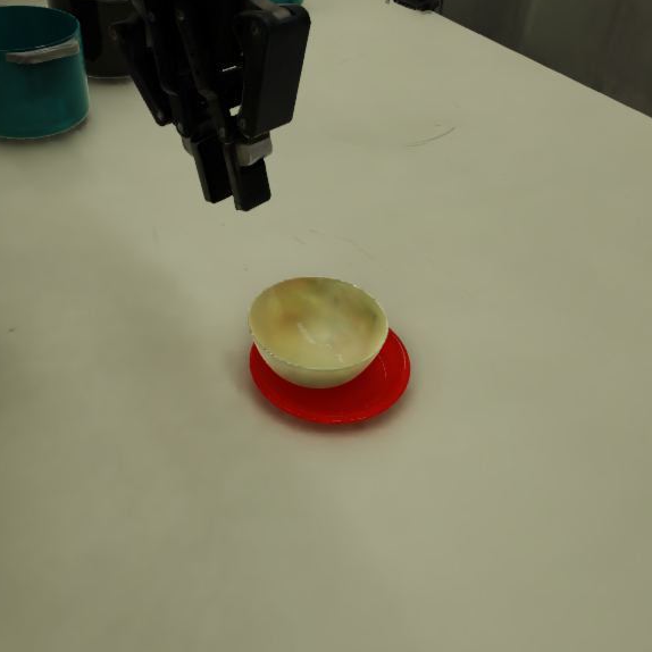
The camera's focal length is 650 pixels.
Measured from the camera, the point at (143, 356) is 398 mm away.
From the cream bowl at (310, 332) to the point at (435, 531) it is 147 mm.
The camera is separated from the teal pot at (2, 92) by 541 mm.
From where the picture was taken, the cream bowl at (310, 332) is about 415 mm away.
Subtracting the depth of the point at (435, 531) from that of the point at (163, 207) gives 191 mm.
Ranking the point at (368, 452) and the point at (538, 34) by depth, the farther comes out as the point at (538, 34).
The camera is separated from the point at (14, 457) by 338 mm.
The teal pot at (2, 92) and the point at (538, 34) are 797 mm apart.
